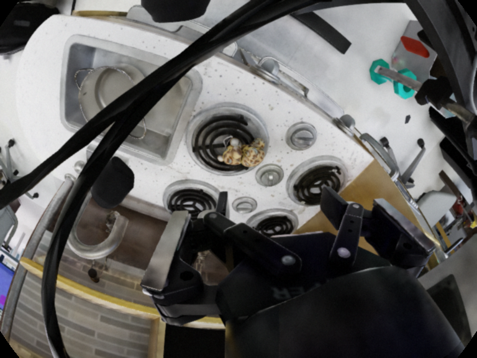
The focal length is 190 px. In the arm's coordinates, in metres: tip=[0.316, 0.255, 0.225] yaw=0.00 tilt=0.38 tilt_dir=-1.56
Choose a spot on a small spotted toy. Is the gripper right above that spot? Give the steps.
Small spotted toy: pixel (245, 155)
Where the gripper would land: (258, 122)
Gap right in the picture ≈ -0.021 m
Gap up in the picture ≈ -0.025 m
Picture right, in the arm's axes = (cos(yaw), sin(yaw)) = (cos(0.00), sin(0.00)) = (1.000, 0.000)
Picture up, in the arm's axes = (-sin(yaw), cos(yaw)) = (0.000, 1.000)
Move = gap right × picture right + gap up × picture up = -0.021 × (1.000, 0.000) + (-0.025) × (0.000, 1.000) = (-0.021, -0.025) m
Goal = tip + move = (0.316, 0.255) + (-0.021, -0.025) = (0.295, 0.230) m
Distance to move = √((-0.021)² + (-0.025)²) = 0.033 m
Lined up (within 0.02 m)? 0.033 ≥ 0.02, so no
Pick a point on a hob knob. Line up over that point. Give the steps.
Hob knob: pixel (305, 140)
Where the gripper would land: (258, 122)
Gap right in the picture ≈ 0.075 m
Gap up in the picture ≈ -0.026 m
Picture right, in the arm's axes = (cos(yaw), sin(yaw)) = (cos(0.00), sin(0.00)) = (1.000, 0.000)
Picture up, in the arm's axes = (-sin(yaw), cos(yaw)) = (0.000, 1.000)
Move = gap right × picture right + gap up × picture up = 0.075 × (1.000, 0.000) + (-0.026) × (0.000, 1.000) = (0.075, -0.026) m
Goal = tip + move = (0.316, 0.255) + (0.075, -0.026) = (0.391, 0.229) m
Distance to move = √(0.075² + (-0.026)²) = 0.079 m
Already lined up (within 0.02 m)? 0.079 ≥ 0.02, so no
